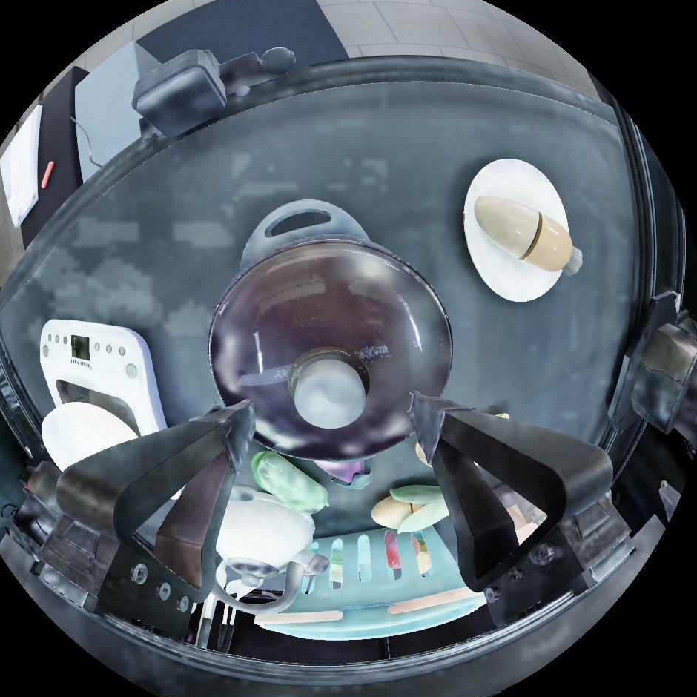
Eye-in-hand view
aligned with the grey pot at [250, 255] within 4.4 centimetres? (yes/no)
no
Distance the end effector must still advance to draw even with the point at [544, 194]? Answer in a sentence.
Looking down the gripper's axis, the fingertips are behind the point at [544, 194] by 6.4 centimetres.
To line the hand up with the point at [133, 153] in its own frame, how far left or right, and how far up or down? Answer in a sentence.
Aligning the claw with the point at [133, 153] in the gripper's own frame takes 14.4 centimetres to the left and 14.7 centimetres up.
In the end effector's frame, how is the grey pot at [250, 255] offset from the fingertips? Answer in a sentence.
Measured from the fingertips in the gripper's own frame, the grey pot at [250, 255] lies 3.6 centimetres to the left, 5.6 centimetres up and 2.8 centimetres forward.
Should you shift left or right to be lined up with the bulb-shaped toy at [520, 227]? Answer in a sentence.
For alignment with the bulb-shaped toy at [520, 227], the direction of travel is right.
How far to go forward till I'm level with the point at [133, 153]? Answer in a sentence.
The point at [133, 153] lies ahead of the gripper tips, along the gripper axis, by 7.8 centimetres.
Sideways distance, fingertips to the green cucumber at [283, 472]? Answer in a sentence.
The lateral offset of the green cucumber at [283, 472] from the gripper fingertips is 3.6 centimetres to the left.
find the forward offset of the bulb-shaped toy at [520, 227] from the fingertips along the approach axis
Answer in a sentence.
The forward distance from the fingertips along the gripper's axis to the bulb-shaped toy at [520, 227] is 4.2 centimetres.
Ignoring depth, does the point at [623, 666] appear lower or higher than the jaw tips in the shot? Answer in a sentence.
In the shot, the point at [623, 666] appears lower than the jaw tips.
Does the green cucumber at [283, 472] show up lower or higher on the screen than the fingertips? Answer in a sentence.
The green cucumber at [283, 472] is lower in the picture.
